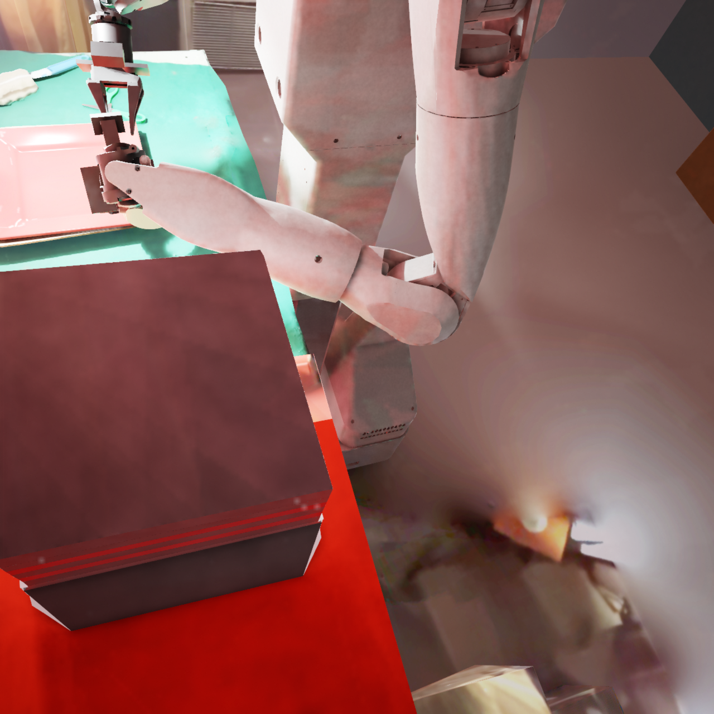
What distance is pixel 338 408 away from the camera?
5.464 feet

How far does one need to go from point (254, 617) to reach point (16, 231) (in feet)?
2.468

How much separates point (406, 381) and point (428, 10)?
1.163 metres

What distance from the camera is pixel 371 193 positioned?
1.018 meters

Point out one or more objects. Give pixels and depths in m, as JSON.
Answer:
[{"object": "layered block", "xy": [155, 537], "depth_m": 0.450}]

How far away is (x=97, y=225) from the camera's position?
3.256 ft

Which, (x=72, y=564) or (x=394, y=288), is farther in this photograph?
(x=394, y=288)

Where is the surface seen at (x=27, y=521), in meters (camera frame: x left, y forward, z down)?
(0.227, 0.408, 0.113)

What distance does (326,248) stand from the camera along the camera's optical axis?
2.548 feet

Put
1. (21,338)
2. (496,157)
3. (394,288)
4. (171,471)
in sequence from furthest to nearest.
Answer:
1. (394,288)
2. (496,157)
3. (21,338)
4. (171,471)

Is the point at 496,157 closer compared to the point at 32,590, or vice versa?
the point at 32,590

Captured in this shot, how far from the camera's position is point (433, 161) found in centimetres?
67.2

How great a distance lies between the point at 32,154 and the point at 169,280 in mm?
738

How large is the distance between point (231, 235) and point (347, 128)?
0.260 m

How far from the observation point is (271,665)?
54.5 cm

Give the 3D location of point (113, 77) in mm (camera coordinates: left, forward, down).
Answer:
(374, 911, -428)

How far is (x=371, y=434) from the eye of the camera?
1668 millimetres

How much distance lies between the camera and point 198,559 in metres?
0.544
